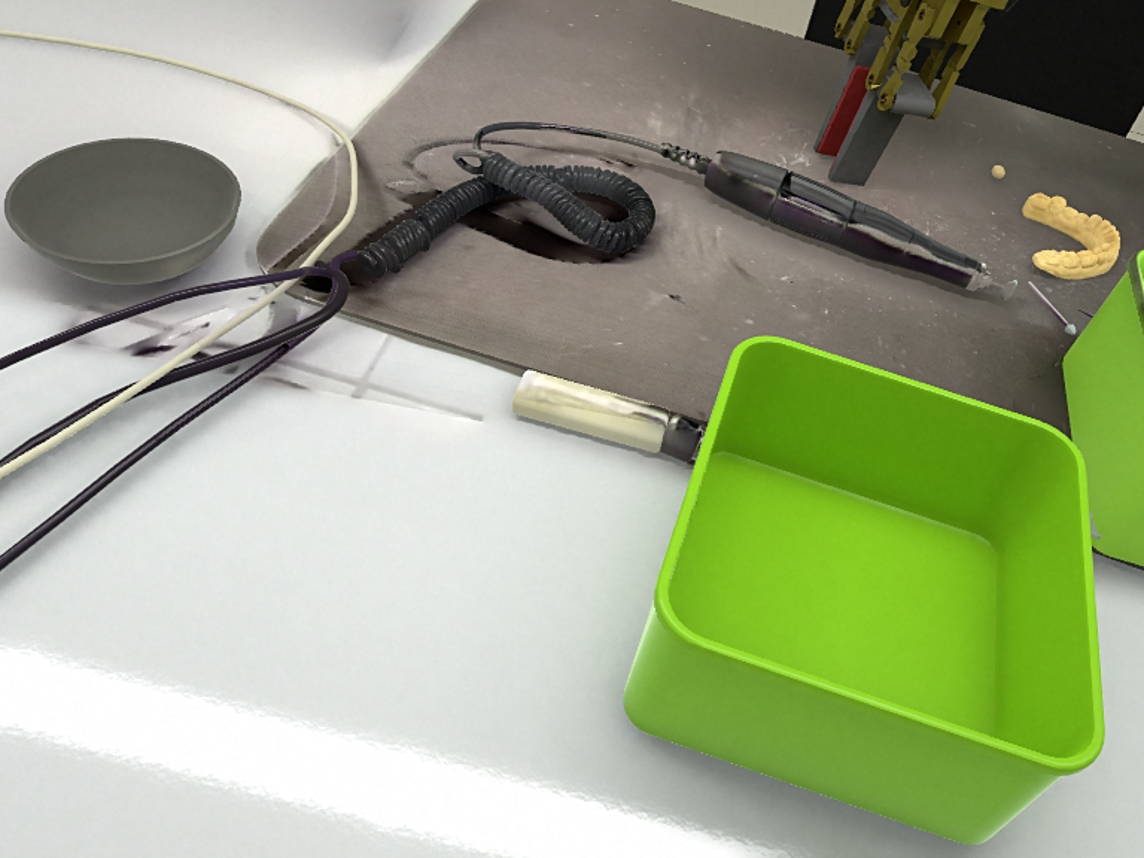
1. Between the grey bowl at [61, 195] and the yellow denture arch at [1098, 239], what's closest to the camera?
the grey bowl
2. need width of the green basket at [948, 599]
~154 millimetres
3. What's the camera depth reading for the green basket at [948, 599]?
~360 millimetres
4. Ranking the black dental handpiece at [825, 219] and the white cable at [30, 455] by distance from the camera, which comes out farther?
the black dental handpiece
